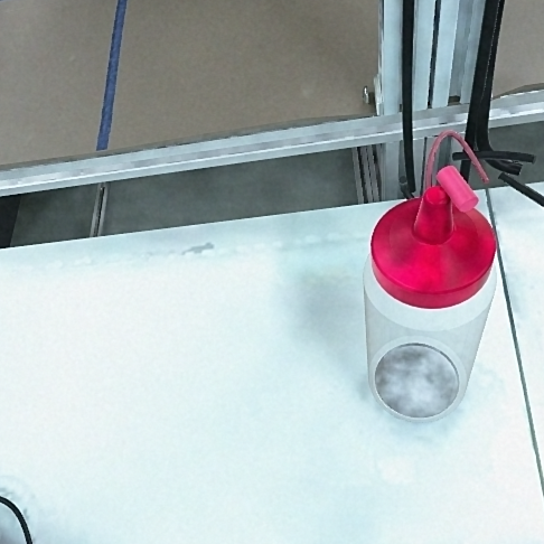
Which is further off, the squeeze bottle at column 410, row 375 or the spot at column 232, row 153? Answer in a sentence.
Of the squeeze bottle at column 410, row 375 and the spot at column 232, row 153, the one sitting further away is the spot at column 232, row 153.
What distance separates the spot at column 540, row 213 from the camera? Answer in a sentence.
From where the picture was taken, the spot at column 540, row 213 is about 48.7 centimetres away.
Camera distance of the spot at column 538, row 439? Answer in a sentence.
In camera coordinates, the spot at column 538, row 439 has a depth of 39.8 centimetres.
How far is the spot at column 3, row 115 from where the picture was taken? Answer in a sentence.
In camera coordinates, the spot at column 3, row 115 has a depth of 52.6 centimetres.
